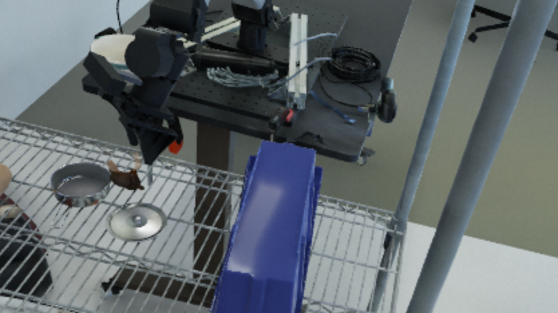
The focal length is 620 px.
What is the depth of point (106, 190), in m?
1.079
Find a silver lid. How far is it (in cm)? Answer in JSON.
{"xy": [126, 220], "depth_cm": 105.4}
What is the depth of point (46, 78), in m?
2.469
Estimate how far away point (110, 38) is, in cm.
133.7
